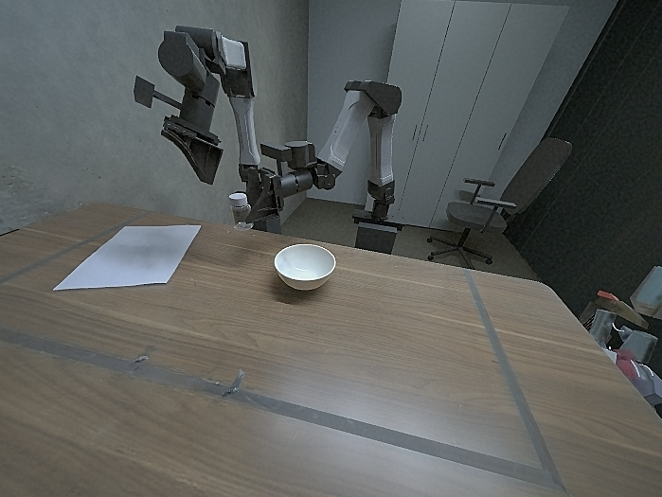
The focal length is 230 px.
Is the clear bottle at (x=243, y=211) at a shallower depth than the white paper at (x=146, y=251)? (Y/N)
Y
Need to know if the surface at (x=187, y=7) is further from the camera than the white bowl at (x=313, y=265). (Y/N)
Y
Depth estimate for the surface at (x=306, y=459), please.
Maybe 27.4 cm.
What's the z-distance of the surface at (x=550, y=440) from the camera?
About 31.3 cm.
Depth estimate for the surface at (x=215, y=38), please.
47.1 cm from the camera.
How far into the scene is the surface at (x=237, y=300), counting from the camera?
About 48.7 cm from the camera.
